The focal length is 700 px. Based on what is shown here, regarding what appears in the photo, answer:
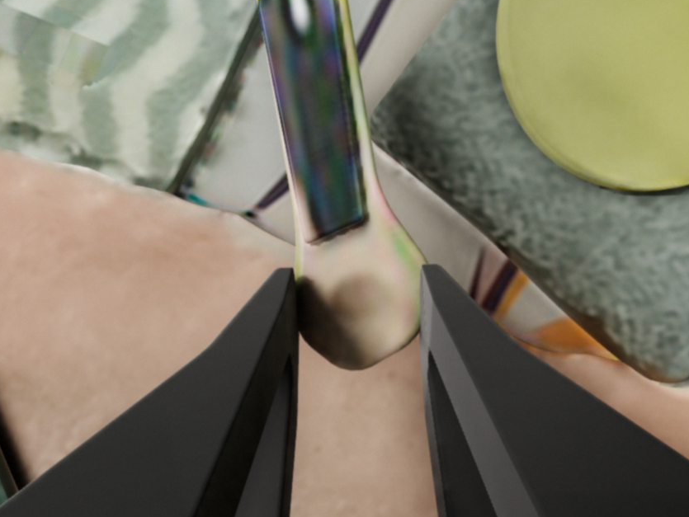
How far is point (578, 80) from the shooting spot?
14.9cm

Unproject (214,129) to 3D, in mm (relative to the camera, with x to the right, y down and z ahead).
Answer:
(-31, -31, 170)

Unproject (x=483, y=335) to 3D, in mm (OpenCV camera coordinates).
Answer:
(17, 9, 86)

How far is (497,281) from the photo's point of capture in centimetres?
16.6

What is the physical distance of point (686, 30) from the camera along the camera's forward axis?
0.491 ft

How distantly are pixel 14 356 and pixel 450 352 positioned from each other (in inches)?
4.59

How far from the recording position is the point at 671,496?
54 mm

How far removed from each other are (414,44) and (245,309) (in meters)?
0.099

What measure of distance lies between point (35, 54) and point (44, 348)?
6.9 cm

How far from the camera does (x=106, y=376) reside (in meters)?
0.161

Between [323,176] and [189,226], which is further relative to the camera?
[189,226]

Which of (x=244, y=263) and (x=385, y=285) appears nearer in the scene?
(x=385, y=285)

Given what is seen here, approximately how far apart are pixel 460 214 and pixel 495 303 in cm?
2.3

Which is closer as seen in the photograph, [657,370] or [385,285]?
[385,285]

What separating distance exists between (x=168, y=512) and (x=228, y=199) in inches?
4.73

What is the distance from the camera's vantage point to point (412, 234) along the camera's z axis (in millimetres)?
167

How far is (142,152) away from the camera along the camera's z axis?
6.45 inches

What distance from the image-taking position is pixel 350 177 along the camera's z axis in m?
0.119

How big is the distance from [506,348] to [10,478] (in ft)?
0.409

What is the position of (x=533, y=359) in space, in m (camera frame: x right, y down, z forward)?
(0.021, 0.011, 0.079)

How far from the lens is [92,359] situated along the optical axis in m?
0.161
